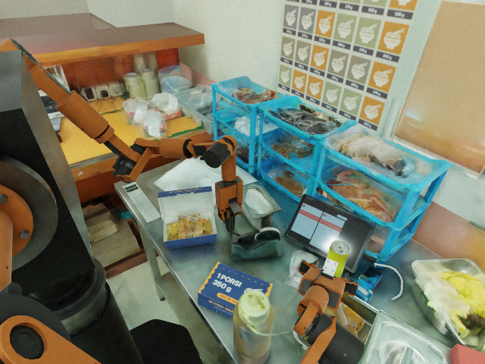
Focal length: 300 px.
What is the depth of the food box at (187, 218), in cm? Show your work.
Real span ~ 18.9 cm
Edge pixels: (184, 188), (191, 245)
Apparent span = sqrt((191 - 184)**2 + (245 - 188)**2) = 57 px
Distance from the camera = focal length * real span / apparent span = 300 * 18.9 / 57 = 99.5 cm
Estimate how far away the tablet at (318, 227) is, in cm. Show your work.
Real span ~ 24.4 cm
Edge pixels: (293, 215), (365, 249)
Apparent span = sqrt((365 - 293)**2 + (249 - 215)**2) = 80 px
Distance from the camera = focal length * real span / apparent span = 300 * 24.4 / 80 = 91.5 cm
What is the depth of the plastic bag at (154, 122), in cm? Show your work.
Real span ~ 12.7 cm
Edge pixels: (141, 126), (165, 120)
Apparent span = sqrt((165 - 141)**2 + (126 - 120)**2) = 25 px
Distance from the camera = focal length * real span / apparent span = 300 * 12.7 / 25 = 152.4 cm
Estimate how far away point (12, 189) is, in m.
0.309
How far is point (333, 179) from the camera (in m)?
1.011
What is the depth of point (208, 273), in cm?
89.8
